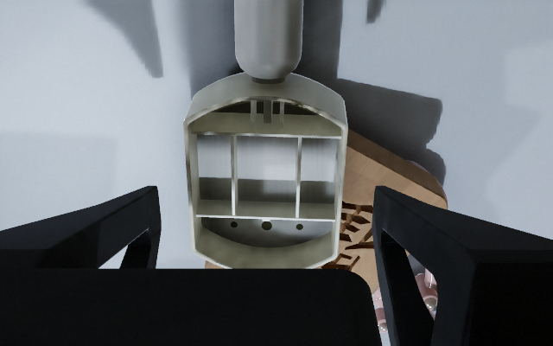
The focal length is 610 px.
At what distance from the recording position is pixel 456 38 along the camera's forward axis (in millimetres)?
206

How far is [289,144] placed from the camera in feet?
0.611

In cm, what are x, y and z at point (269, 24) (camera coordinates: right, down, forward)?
(-0.2, -3.9, 15.9)

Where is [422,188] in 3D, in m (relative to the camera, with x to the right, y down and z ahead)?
(0.050, 0.005, 0.209)

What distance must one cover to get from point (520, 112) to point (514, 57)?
0.027m

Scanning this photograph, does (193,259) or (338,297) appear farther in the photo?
(193,259)

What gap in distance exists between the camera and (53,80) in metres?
0.182

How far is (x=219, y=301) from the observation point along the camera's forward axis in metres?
0.090

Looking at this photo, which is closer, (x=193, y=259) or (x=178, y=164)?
(x=178, y=164)

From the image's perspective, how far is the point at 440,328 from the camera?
0.114 metres

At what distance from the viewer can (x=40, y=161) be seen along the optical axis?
0.200m

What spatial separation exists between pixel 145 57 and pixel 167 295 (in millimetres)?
110

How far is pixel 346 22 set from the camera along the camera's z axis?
7.56 inches

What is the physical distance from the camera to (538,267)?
0.095m

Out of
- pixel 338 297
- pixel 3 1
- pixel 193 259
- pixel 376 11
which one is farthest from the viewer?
pixel 193 259

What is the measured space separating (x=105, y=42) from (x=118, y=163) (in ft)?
0.149

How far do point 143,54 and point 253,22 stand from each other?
4.2 centimetres
